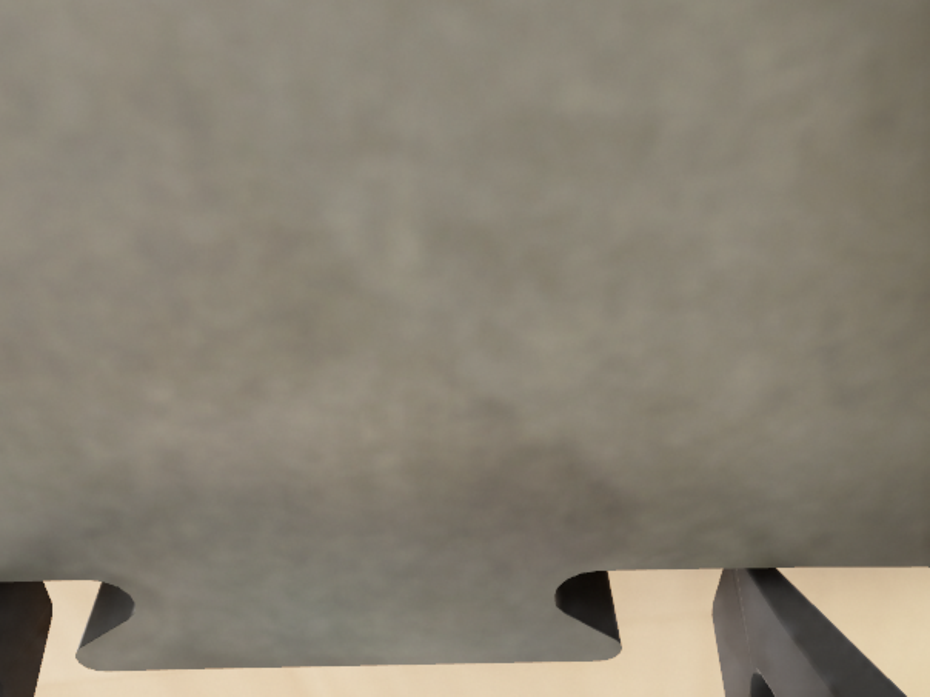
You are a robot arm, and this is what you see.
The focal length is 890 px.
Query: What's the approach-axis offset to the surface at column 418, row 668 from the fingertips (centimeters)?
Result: 2.4 centimetres from the fingertips.
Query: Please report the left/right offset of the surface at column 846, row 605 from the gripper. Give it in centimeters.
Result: Best guess: 8.3 centimetres right.
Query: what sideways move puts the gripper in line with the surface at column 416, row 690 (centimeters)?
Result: I'd say 0.3 centimetres right.
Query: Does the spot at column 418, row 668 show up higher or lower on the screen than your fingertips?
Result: The spot at column 418, row 668 is lower in the image.
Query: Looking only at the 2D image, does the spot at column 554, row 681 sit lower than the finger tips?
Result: Yes.
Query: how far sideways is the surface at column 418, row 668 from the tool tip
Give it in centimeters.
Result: Close to 0.4 centimetres right.
